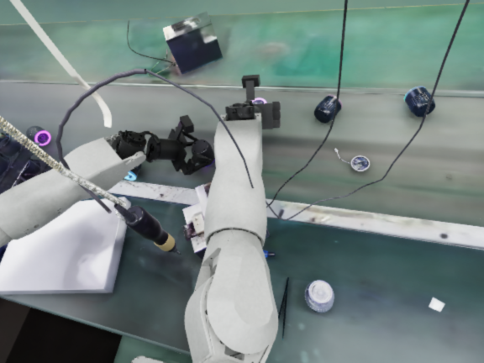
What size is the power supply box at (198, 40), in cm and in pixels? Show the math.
Physical span ~ 16.2 cm
Endpoints: (171, 51), (215, 34)
Apparent span = sqrt((215 - 171)**2 + (51 - 34)**2) = 47 px
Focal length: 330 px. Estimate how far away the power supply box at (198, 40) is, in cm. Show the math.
Distance = focal length * physical span / apparent span = 330 * 16.2 / 47 = 113.7 cm
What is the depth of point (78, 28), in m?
1.54
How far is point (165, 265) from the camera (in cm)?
84.6
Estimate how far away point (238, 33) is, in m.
1.25
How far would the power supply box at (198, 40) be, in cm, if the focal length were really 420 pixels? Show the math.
Distance = focal length * physical span / apparent span = 420 * 16.2 / 47 = 144.8 cm
